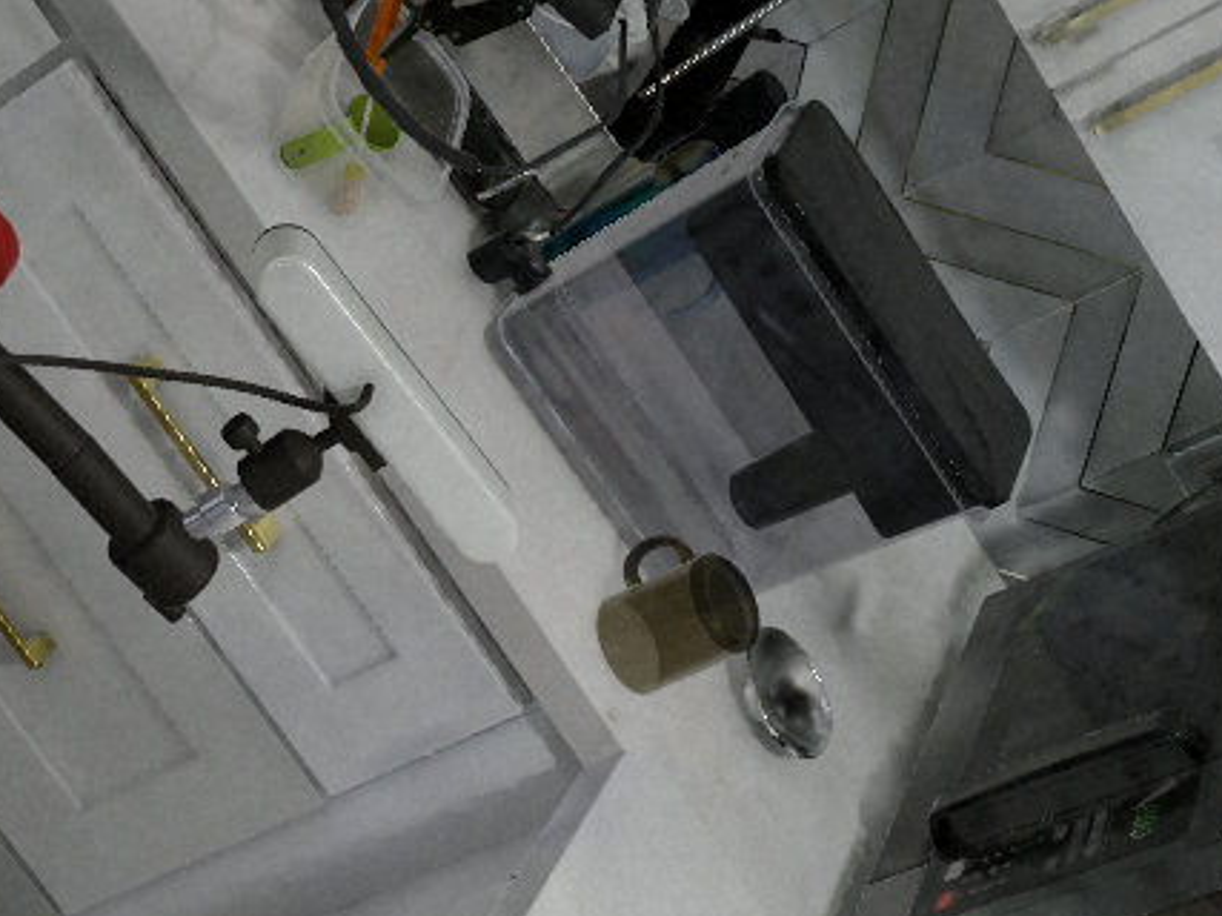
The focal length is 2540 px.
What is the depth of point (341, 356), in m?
1.04
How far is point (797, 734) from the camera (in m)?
1.84
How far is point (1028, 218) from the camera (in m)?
2.10
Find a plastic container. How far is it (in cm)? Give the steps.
Pixel: (768, 465)
Endpoints: (636, 209), (807, 577)
Size in pixels = √((807 − 636)² + (577 − 209)²) = 406 px
Real size ≈ 27.7 cm
Depth = focal length × real size / size in pixels = 2540 × 27.7 / 406 = 173.3 cm
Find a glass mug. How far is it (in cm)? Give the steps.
Pixel: (671, 619)
Endpoints: (598, 640), (743, 574)
Size in pixels = √((743 − 598)² + (640 − 574)²) = 159 px
Real size ≈ 10.8 cm
Depth = focal length × real size / size in pixels = 2540 × 10.8 / 159 = 172.5 cm
